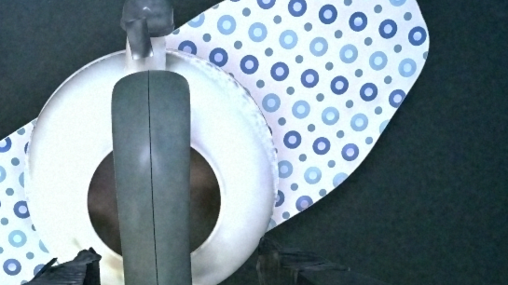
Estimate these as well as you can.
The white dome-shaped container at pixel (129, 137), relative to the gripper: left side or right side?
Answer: Left
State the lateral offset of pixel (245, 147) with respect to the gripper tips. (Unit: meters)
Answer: 0.032 m to the right
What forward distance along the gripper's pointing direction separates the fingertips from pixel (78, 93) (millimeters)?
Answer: About 96 mm
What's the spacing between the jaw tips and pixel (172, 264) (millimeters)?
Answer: About 18 mm
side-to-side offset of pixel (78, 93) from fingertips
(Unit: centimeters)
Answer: 3.6 cm to the left
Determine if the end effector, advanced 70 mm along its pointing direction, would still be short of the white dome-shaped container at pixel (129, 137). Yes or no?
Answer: No
